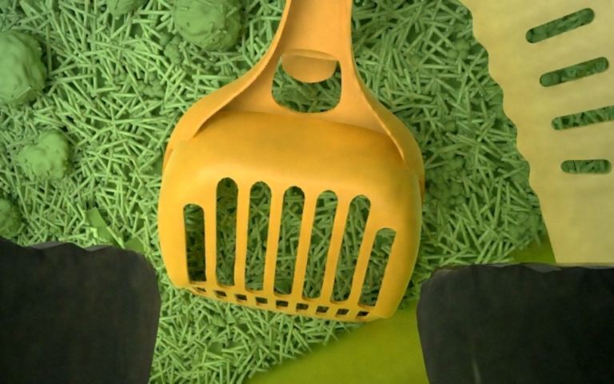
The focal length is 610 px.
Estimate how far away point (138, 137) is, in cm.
25.2
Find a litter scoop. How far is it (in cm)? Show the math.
Position in the image: (265, 145)
Edges: (167, 143), (424, 168)
Span in the image = sqrt((424 - 167)^2 + (168 - 143)^2) = 258 px
Physical span ≈ 9.2 cm
Depth = focal length * physical span / span in the image = 610 * 9.2 / 258 = 21.8 cm
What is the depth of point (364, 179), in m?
0.196
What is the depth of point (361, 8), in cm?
22.9
